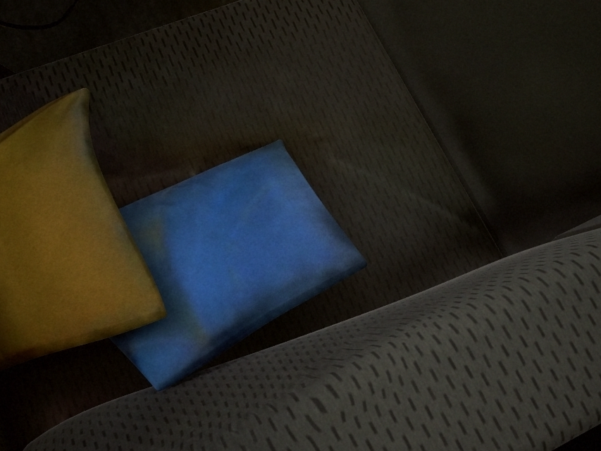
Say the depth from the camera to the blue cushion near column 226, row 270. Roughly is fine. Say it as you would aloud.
seventy-six centimetres
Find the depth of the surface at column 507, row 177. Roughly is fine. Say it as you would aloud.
ninety-nine centimetres
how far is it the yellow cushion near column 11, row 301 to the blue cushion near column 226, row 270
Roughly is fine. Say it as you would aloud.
twenty-three centimetres
